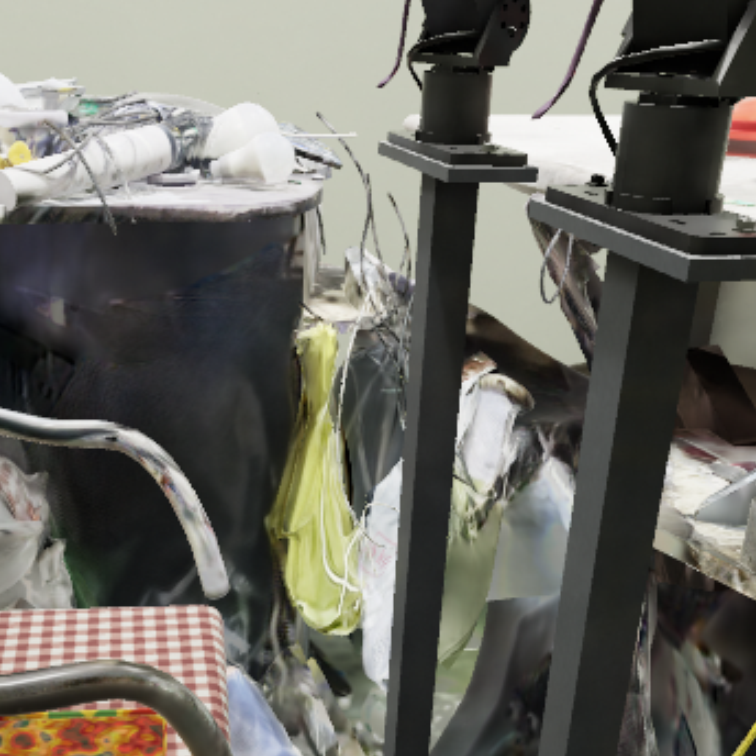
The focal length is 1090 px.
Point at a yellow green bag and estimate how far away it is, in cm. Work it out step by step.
Pixel: (315, 517)
Opposite edges: (316, 323), (316, 630)
Apparent size = 630 - 323 = 307 px
True size: about 42.6 cm
Depth = focal length * true size / apparent size = 1090 * 42.6 / 307 = 151.3 cm
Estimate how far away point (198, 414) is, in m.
1.49
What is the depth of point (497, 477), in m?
1.50
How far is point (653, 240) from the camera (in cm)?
60.8
